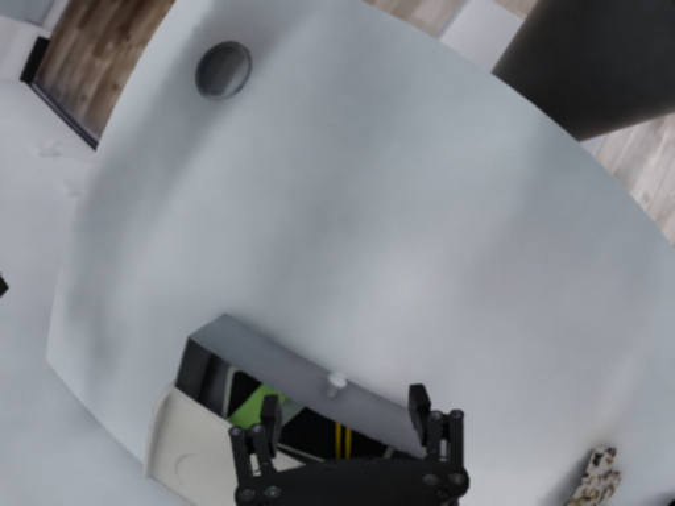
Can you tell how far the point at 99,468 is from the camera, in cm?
32 centimetres.

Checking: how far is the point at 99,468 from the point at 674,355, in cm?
69 centimetres.

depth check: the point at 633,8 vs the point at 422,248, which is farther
The point at 422,248.

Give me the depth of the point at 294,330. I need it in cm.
29 centimetres.

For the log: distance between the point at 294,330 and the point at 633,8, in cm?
35 centimetres.

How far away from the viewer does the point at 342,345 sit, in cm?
28 centimetres.

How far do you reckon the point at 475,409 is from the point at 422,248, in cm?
15 centimetres.

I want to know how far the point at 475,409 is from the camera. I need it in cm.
27 centimetres.

